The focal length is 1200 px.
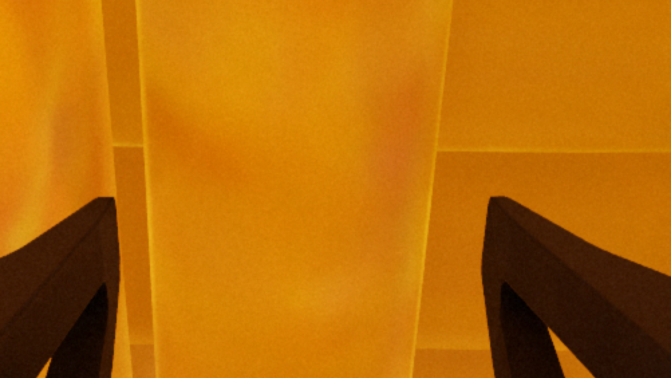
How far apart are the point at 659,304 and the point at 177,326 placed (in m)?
0.107

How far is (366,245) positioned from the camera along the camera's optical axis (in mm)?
197

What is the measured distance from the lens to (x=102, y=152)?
204mm

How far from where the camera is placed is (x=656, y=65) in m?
0.234

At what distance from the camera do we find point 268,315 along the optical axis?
201mm

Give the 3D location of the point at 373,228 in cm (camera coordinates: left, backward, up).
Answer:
(-0.6, -19.6, -0.6)

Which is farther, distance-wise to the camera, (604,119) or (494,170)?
(494,170)

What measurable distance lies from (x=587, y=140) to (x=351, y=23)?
0.298 feet

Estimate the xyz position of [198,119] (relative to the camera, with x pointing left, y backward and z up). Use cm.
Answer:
(2.1, -18.4, 1.1)

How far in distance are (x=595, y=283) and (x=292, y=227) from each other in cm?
6.6

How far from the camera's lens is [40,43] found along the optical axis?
17.9 cm

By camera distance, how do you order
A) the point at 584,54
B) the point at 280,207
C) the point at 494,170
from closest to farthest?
1. the point at 280,207
2. the point at 584,54
3. the point at 494,170

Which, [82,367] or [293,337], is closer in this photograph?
[82,367]

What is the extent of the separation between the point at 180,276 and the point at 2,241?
31mm

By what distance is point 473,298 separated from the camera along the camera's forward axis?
263 millimetres

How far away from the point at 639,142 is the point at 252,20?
109 millimetres

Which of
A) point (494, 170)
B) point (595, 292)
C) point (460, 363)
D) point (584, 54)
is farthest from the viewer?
point (460, 363)

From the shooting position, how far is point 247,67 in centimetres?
17.5

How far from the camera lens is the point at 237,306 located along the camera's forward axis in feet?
0.659

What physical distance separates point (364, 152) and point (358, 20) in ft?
0.077

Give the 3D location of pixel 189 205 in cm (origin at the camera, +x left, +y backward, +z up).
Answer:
(2.4, -19.4, -0.3)

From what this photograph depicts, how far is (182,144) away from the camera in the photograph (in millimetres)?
189

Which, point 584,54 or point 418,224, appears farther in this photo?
point 584,54
